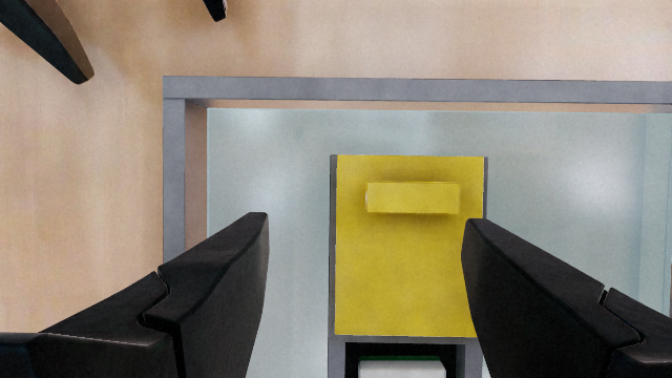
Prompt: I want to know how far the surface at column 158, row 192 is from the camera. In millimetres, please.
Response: 190 millimetres.

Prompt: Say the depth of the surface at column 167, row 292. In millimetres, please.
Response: 71 millimetres.

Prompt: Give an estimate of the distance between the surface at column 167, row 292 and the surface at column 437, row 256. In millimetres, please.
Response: 88 millimetres.

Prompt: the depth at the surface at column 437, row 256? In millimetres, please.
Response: 143 millimetres.

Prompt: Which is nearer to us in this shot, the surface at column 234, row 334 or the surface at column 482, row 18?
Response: The surface at column 234, row 334.

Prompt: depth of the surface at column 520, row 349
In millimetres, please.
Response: 83 millimetres.

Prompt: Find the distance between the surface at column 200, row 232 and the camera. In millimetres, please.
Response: 153 millimetres.

